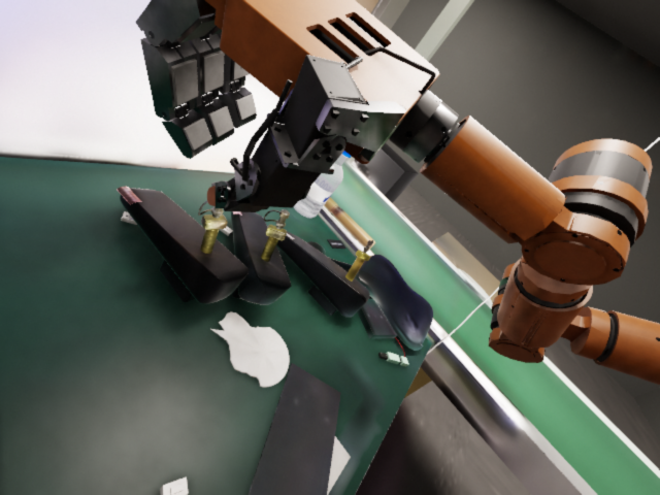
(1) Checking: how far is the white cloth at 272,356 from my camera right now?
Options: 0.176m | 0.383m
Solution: 0.383m
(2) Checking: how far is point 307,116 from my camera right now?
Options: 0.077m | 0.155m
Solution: 0.155m
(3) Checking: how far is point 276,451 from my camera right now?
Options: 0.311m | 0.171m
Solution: 0.311m
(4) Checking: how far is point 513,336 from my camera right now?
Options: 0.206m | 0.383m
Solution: 0.383m
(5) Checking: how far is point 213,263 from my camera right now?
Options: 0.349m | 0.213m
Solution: 0.349m
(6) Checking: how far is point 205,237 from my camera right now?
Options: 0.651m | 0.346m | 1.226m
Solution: 0.346m
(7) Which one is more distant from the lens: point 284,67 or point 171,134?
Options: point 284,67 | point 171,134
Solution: point 171,134
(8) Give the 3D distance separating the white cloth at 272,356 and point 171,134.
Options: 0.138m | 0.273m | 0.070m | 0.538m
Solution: 0.273m
